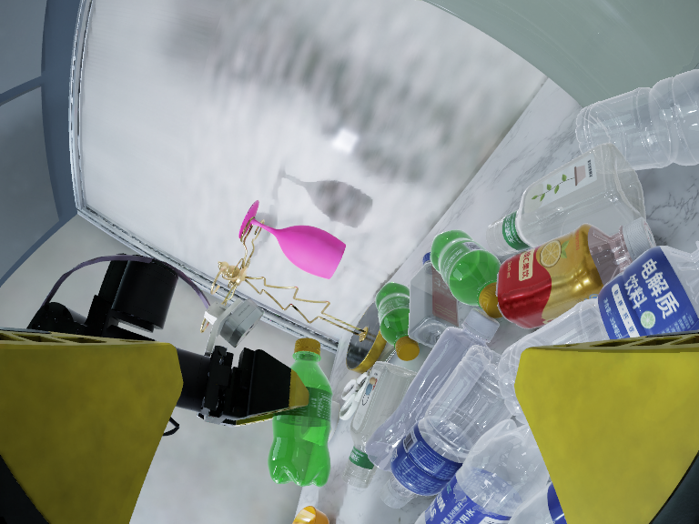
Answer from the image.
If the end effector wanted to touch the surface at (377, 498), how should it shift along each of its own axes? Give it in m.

0.034 m to the right; 0.295 m down; 0.175 m forward

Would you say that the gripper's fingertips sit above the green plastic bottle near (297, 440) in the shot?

yes

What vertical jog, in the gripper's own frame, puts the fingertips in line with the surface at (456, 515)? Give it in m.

0.139 m down

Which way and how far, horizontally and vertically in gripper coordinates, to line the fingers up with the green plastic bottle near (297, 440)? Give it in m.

0.048 m to the left; 0.164 m down

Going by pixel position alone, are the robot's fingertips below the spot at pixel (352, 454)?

no

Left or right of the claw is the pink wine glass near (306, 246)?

left

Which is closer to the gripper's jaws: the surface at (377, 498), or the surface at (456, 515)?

the surface at (456, 515)

